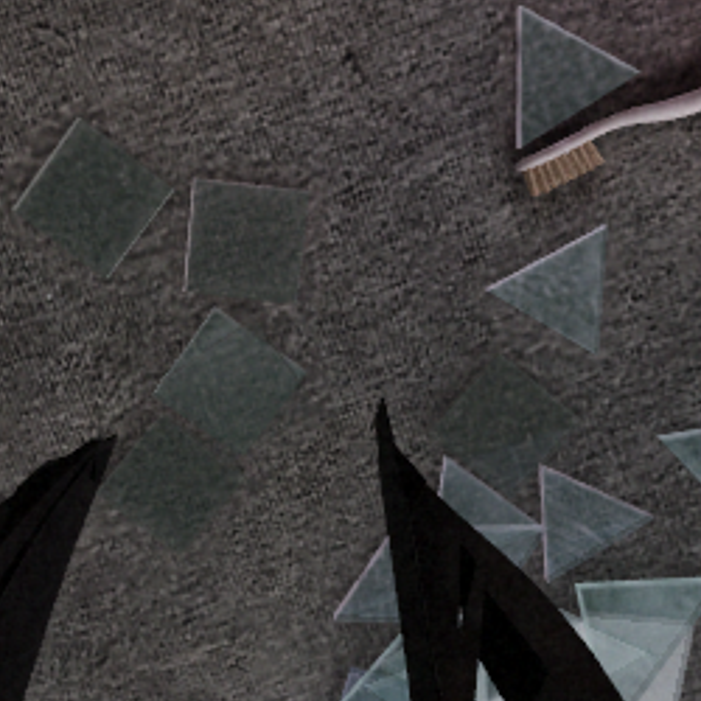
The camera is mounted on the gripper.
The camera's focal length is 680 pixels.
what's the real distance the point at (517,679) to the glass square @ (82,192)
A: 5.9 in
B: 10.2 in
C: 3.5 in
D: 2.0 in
B
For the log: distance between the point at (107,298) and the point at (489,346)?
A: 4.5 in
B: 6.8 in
B
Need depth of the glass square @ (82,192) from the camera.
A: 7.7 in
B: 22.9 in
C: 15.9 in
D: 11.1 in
D
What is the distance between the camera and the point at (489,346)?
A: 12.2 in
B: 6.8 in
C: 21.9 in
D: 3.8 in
A
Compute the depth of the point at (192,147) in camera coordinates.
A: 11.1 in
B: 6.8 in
A
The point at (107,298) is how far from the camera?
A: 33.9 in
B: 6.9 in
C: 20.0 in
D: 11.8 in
D
